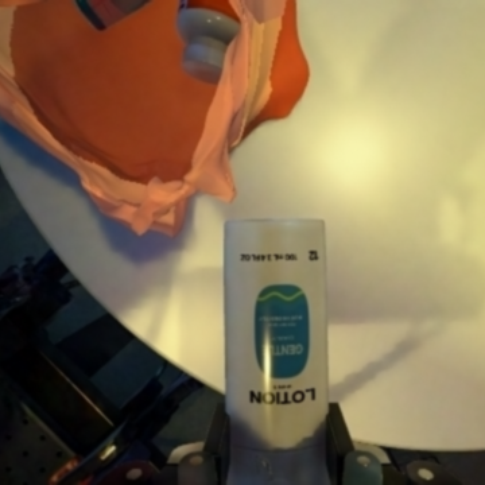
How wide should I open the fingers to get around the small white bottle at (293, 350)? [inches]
1.7
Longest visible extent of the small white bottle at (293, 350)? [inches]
3.7
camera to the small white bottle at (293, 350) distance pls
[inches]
5.6
